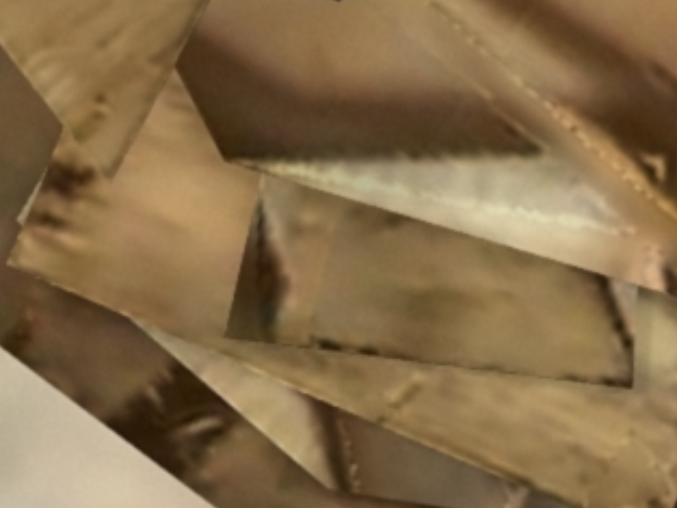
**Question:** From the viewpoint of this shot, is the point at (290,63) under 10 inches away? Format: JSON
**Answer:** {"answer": false}

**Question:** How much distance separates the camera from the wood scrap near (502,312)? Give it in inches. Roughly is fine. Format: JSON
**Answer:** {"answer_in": 26}

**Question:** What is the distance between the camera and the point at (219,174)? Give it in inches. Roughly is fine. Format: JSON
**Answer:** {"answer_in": 26}

